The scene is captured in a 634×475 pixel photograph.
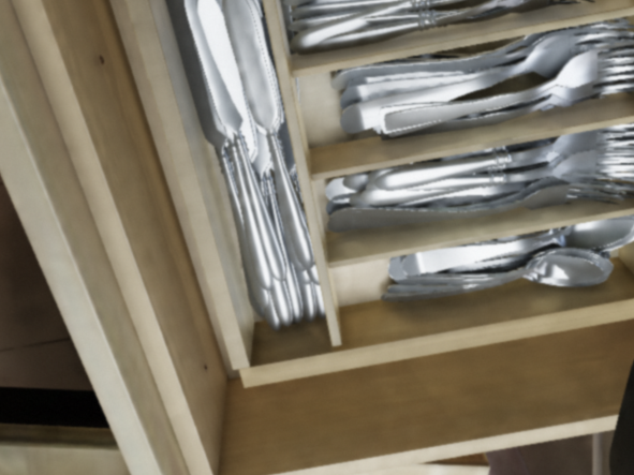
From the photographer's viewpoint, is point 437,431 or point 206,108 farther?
point 437,431

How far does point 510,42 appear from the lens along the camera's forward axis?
0.448 metres

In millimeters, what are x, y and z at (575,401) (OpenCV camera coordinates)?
(185, 118, 480)

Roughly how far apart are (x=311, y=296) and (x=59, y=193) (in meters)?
0.223

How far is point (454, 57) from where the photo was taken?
439mm

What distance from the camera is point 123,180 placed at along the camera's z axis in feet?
1.306

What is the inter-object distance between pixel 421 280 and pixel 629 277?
0.156 meters

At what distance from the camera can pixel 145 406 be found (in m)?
0.402

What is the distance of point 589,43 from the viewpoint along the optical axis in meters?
0.436

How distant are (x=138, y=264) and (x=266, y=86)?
0.137 m

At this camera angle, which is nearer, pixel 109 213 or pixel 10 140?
pixel 10 140

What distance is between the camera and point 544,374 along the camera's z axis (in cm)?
51.0

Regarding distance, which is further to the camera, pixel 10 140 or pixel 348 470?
pixel 348 470

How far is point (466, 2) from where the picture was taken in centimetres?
43.5

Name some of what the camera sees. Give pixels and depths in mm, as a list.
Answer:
- table knives (267,248): 479 mm
- metal utensils (587,272): 488 mm
- fork (576,164): 457 mm

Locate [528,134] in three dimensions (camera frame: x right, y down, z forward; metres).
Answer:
(0.135, -0.066, 0.428)

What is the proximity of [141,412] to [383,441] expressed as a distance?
0.179 metres

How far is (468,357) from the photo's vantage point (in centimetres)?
54.4
